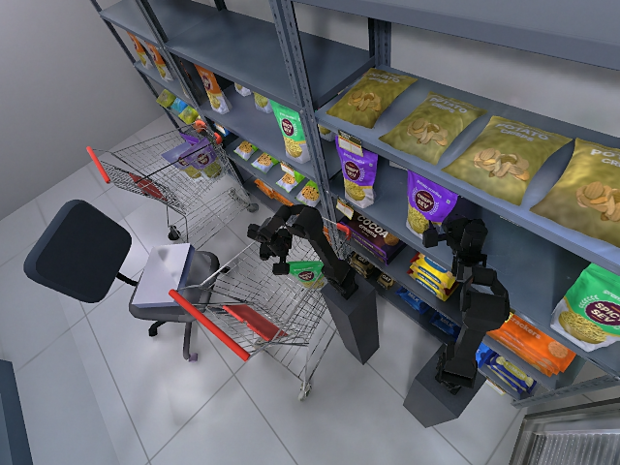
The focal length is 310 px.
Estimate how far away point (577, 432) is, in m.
1.051
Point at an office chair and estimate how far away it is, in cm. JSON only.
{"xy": [69, 262], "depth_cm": 142.8}
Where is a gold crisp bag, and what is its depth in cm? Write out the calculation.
Location: (488, 166)
Edges: (480, 133), (533, 176)
Apparent span = √((533 - 480)² + (176 - 133)²) = 68 px
Physical span ≈ 18.3 cm
Distance from the camera = focal length × physical span / apparent span = 310 × 18.3 / 68 = 83.4 cm
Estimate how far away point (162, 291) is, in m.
1.641
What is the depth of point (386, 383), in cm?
167.5
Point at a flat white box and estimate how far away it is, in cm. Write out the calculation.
Location: (166, 266)
Edges: (155, 307), (172, 244)
Apparent span = √((172 - 155)² + (307 - 244)²) = 65 px
Physical span ≈ 36.8 cm
Distance from the camera = focal length × physical span / apparent span = 310 × 36.8 / 65 = 175.5 cm
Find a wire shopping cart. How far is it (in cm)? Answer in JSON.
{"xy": [259, 326], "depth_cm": 127.1}
